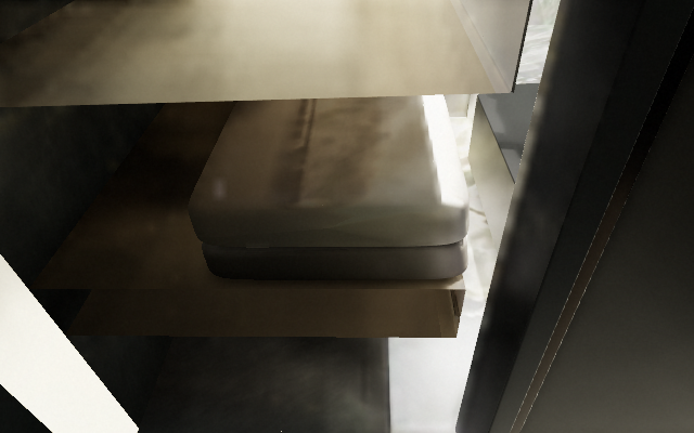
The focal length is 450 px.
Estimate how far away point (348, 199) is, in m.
0.479
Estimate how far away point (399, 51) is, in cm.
45.2
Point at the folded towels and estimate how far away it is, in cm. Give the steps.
Pixel: (401, 269)
Opposite edges: (207, 263), (468, 257)
Size in the image = √((468 - 207)² + (263 - 257)²) = 261 px
Real size ≈ 31.2 cm
Depth = focal length × real size / size in the image = 450 × 31.2 / 261 = 53.8 cm
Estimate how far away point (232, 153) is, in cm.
56.3
